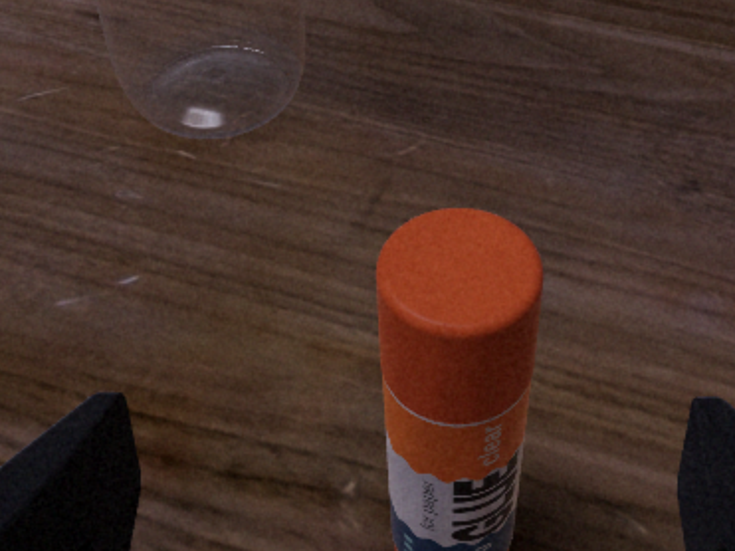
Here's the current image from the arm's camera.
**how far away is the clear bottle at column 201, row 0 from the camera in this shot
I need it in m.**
0.285

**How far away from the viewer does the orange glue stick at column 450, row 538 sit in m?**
0.203

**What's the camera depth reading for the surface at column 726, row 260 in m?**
0.290

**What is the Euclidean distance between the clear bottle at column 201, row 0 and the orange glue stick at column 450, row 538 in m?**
0.166

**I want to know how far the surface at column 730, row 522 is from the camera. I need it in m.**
0.092

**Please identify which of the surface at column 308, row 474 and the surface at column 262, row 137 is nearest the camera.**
surface at column 308, row 474

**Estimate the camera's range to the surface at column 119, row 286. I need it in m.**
0.295

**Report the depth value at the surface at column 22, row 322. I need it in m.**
0.288

